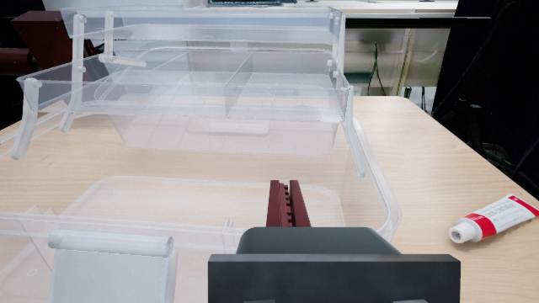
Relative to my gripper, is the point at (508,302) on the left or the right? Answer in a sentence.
The point at (508,302) is positioned to the gripper's right.

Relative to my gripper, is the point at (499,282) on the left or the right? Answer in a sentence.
The point at (499,282) is positioned to the gripper's right.

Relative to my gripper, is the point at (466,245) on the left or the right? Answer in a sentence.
The point at (466,245) is positioned to the gripper's right.

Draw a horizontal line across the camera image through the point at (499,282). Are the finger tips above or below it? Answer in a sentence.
The finger tips appear above the point at (499,282) in the camera image.

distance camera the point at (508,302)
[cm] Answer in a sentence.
The z-distance from the camera to the point at (508,302) is 22 cm.

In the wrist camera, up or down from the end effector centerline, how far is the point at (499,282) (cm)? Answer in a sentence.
The up/down move of the end effector in its own frame that lines it up with the point at (499,282) is 12 cm down.

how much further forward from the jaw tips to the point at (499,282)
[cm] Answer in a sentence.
Looking down the gripper's axis, the fingertips are behind the point at (499,282) by 5 cm.

